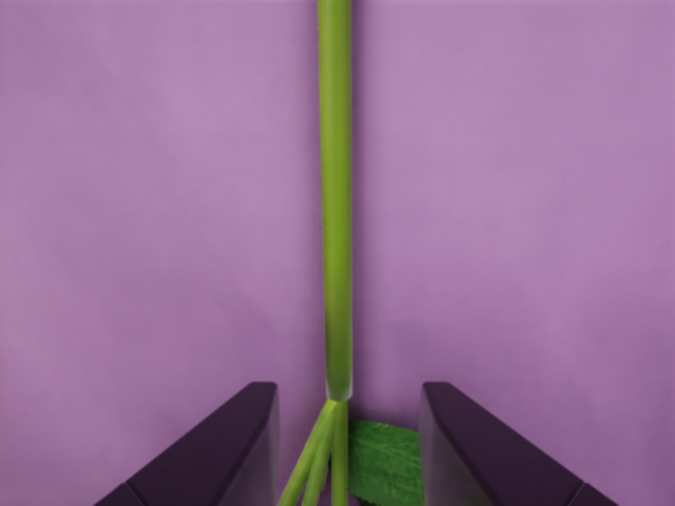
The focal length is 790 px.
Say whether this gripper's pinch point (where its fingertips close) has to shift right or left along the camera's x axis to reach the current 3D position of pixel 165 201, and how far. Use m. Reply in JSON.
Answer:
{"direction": "left", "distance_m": 0.033}

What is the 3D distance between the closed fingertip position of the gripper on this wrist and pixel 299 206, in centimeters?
4.1

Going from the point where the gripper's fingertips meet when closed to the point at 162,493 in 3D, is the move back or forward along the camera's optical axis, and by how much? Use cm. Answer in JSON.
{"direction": "back", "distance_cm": 3.9}

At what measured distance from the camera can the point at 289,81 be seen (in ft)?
0.439

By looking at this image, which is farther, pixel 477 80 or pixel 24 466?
pixel 24 466

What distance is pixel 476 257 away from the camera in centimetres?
14.9

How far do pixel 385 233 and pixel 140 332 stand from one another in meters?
0.052

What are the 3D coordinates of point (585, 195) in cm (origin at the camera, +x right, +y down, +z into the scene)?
(4.5, -1.0, 14.3)

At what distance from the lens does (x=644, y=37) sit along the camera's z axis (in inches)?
5.13

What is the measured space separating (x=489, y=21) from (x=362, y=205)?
38 millimetres

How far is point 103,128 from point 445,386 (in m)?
0.073

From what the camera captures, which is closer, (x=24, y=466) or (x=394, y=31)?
(x=394, y=31)

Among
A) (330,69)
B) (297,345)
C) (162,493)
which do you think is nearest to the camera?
(162,493)

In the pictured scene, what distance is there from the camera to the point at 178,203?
14.4cm

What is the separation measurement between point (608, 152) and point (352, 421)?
7.3cm

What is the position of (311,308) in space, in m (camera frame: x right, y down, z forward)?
(-0.005, 0.011, 0.154)

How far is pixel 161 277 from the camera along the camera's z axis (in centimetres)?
15.1

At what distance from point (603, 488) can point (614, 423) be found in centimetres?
1.8

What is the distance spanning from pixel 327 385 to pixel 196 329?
0.028 m

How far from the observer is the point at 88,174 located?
0.464 ft

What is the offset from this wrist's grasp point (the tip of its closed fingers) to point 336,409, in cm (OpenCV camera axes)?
(-0.2, 0.9, 4.1)

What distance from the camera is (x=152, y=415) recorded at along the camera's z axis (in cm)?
16.5

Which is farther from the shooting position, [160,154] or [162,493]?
[160,154]

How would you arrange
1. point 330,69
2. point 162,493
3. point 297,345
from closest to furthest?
point 162,493
point 330,69
point 297,345

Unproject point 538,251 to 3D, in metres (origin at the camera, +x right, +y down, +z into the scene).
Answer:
(0.037, 0.000, 0.148)

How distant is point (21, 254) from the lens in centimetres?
14.8

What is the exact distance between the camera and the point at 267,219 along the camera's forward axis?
0.476 ft
